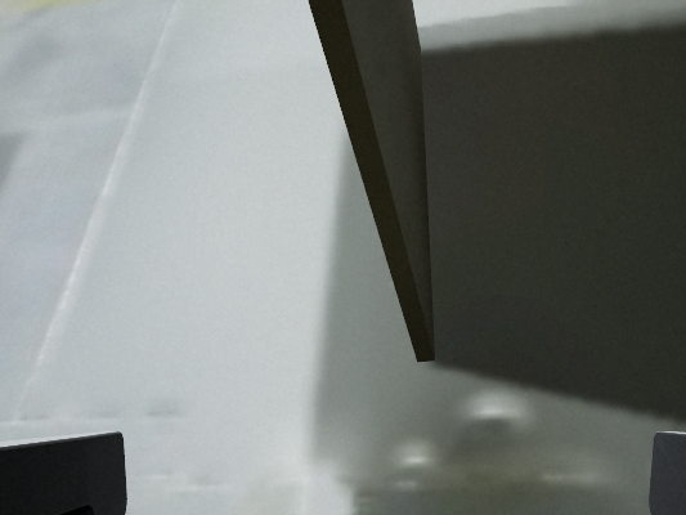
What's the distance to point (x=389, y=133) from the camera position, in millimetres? 523 mm
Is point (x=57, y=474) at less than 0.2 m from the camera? Yes
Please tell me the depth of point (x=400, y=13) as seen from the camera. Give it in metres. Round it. 0.74 m
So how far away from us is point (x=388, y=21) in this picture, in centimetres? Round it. 60 cm
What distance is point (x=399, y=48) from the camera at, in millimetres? 679 mm
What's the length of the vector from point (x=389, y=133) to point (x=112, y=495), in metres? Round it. 0.44 m
